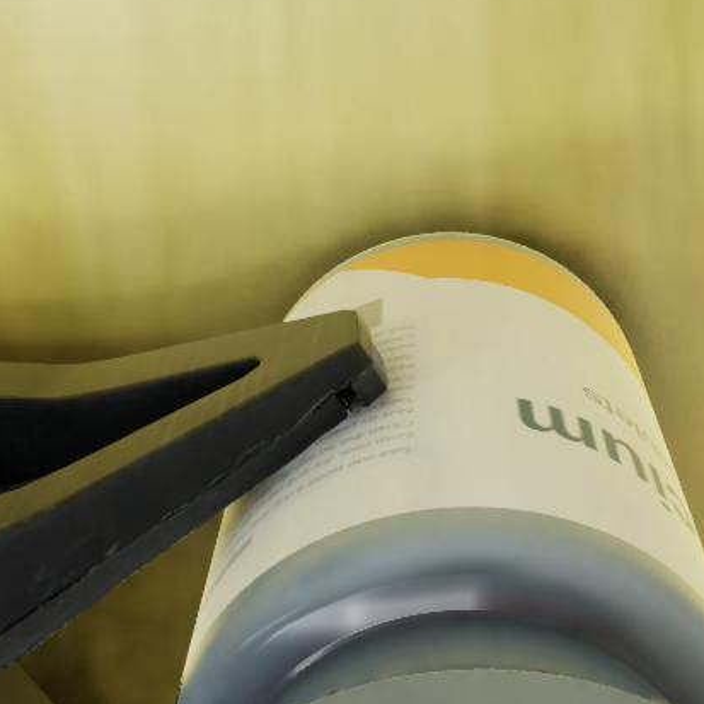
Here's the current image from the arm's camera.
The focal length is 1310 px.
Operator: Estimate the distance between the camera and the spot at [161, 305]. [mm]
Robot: 175 mm.
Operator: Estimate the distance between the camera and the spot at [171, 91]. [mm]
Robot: 165 mm.
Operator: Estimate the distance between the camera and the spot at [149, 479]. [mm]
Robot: 116 mm.
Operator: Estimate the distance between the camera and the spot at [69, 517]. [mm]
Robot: 114 mm.
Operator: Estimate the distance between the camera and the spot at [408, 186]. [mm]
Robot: 167 mm.
